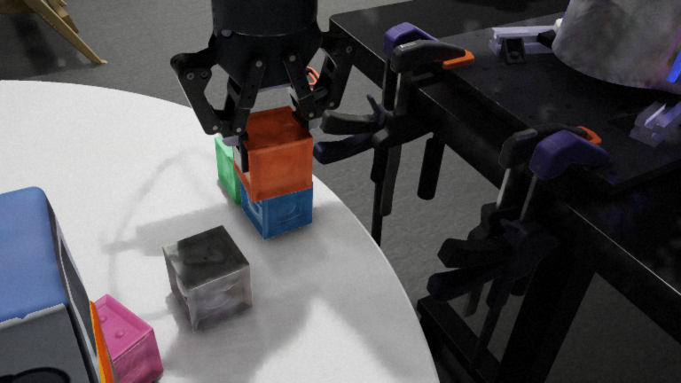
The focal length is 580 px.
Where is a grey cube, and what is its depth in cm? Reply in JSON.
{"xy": [206, 298], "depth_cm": 46.3}
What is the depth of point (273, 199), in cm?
54.1
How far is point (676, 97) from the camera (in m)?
0.566
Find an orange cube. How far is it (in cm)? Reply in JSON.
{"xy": [271, 176], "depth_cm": 47.1}
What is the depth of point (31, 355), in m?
0.205
